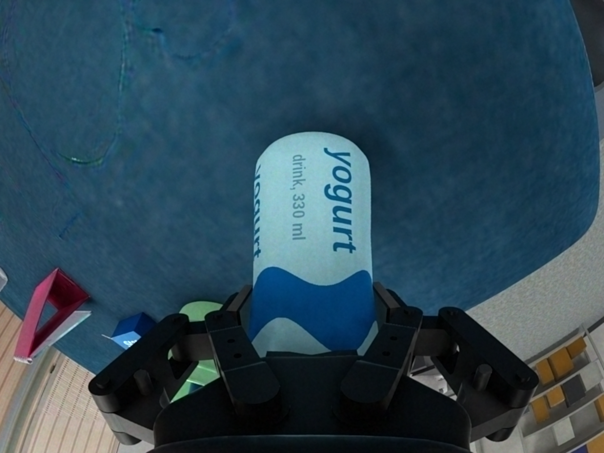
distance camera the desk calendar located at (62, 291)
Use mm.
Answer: 359
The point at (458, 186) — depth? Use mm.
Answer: 213
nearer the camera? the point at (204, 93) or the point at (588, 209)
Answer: point at (204, 93)
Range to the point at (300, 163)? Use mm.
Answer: 126
